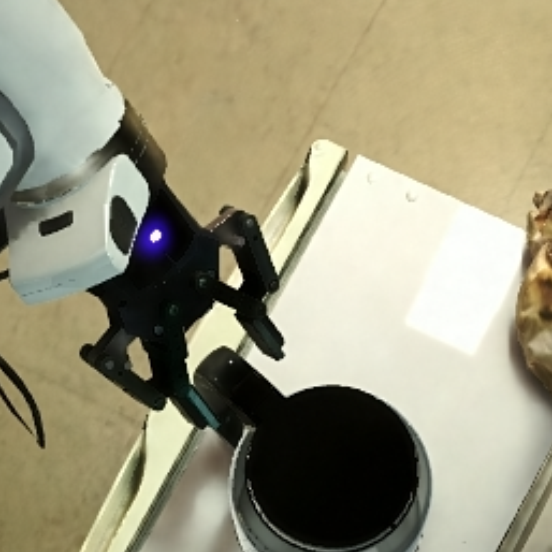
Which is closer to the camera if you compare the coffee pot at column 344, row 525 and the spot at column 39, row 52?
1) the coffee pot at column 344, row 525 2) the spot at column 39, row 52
2)
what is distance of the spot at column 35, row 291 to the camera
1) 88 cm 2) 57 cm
1)
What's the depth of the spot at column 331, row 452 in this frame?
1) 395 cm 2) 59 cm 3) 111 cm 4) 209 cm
3)
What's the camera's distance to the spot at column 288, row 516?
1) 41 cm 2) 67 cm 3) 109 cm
3)
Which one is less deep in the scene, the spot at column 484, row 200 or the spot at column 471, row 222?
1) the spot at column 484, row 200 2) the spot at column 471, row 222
2)
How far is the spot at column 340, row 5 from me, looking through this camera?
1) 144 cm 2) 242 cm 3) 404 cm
2)
